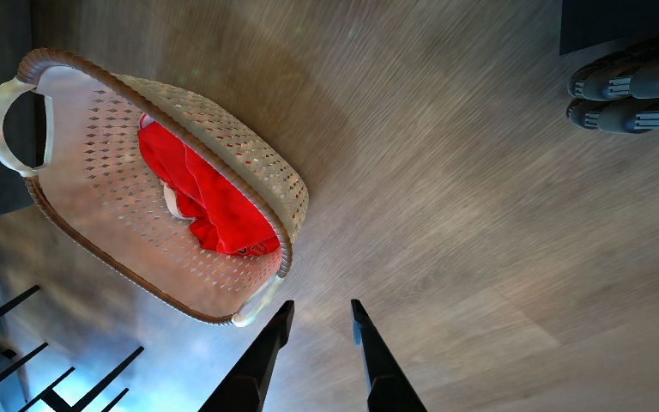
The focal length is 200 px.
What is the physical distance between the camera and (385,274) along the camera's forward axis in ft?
1.21

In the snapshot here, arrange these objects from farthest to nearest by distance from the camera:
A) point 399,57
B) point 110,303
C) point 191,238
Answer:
point 110,303
point 191,238
point 399,57

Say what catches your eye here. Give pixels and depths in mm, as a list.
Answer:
- chair [88, 395]: 596 mm
- laundry basket [75, 86]: 198 mm

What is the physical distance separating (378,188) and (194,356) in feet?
2.64

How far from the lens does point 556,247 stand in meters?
0.29

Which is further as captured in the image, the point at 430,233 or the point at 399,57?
the point at 430,233

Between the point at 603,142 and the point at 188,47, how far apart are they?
1.721ft

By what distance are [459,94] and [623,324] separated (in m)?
0.44

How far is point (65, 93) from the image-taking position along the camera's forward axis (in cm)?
19.8

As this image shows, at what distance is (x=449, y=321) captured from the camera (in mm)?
386

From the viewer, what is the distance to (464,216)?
29.8cm

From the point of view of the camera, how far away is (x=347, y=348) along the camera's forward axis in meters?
0.48

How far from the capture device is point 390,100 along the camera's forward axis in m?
0.26

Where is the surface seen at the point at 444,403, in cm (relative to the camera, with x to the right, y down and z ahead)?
(28.0, 47.9, 49.6)

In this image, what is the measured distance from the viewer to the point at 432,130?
261mm

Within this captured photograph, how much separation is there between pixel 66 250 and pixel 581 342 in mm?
1158

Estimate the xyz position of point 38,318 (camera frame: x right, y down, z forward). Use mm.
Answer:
(-1127, 433, 791)

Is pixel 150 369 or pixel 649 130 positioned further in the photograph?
pixel 150 369
